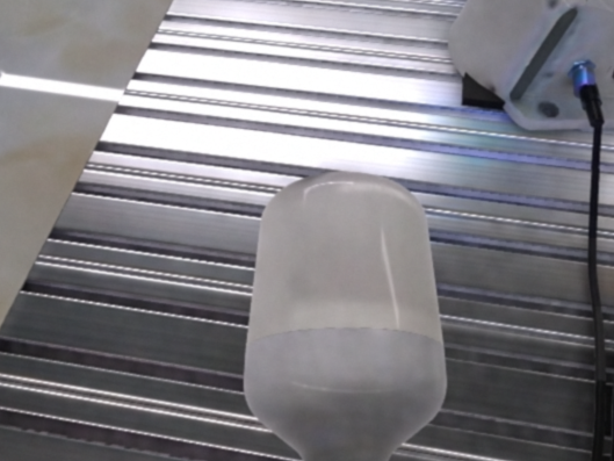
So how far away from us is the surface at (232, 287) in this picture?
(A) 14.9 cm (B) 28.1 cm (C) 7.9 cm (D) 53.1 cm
B
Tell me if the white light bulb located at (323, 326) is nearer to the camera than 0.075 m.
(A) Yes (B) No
B
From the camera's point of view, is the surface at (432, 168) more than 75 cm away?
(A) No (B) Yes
A
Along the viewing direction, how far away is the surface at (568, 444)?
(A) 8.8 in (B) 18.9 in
A
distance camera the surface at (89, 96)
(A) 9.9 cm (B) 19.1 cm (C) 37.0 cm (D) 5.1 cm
C
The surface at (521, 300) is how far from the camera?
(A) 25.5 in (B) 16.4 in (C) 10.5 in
C
